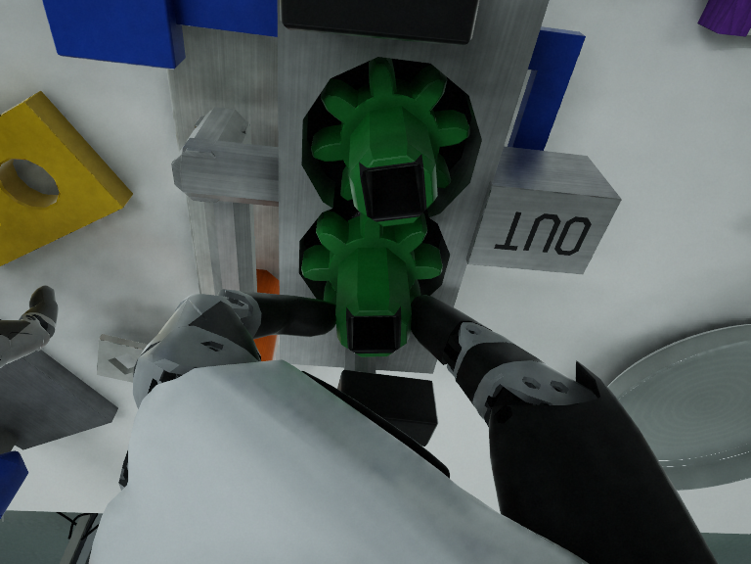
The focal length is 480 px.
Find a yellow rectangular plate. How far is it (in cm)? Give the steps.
Location: (43, 222)
Edges: (9, 108), (68, 233)
Size in the image = √((68 − 9)² + (233 − 108)²) = 138 px
Actual size ≈ 6.4 cm
Depth = focal length × actual size ÷ size in the image = 480 × 6.4 ÷ 138 = 22.3 cm
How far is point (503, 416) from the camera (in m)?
0.11
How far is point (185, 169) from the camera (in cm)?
14.9
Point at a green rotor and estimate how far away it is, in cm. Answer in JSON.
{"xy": [388, 269], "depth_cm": 14.5}
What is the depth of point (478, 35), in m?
0.12
